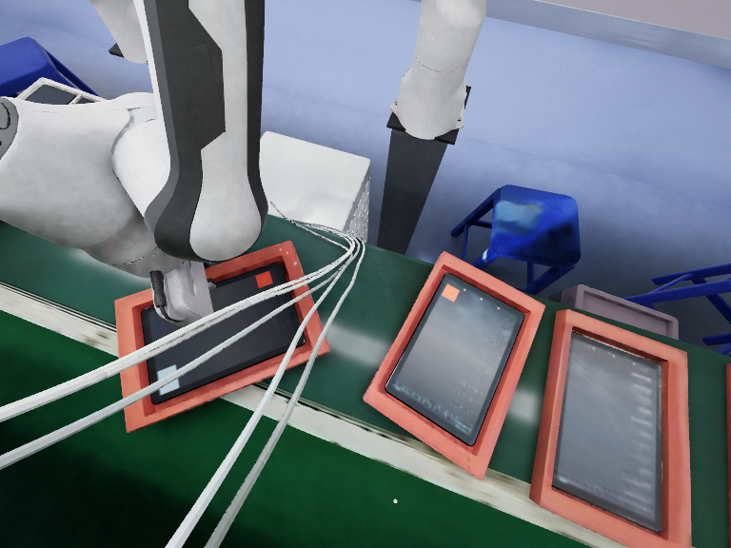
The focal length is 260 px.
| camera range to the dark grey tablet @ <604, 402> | 41.3 centimetres. |
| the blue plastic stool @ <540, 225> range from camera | 88.3 centimetres. |
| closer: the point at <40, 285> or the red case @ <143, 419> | The red case @ <143, 419>. |
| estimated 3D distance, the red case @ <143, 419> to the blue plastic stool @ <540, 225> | 112.0 centimetres. |
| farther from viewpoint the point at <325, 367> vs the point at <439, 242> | The point at <439, 242>. |
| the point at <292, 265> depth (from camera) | 45.1 centimetres. |
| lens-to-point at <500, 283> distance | 46.9 centimetres. |
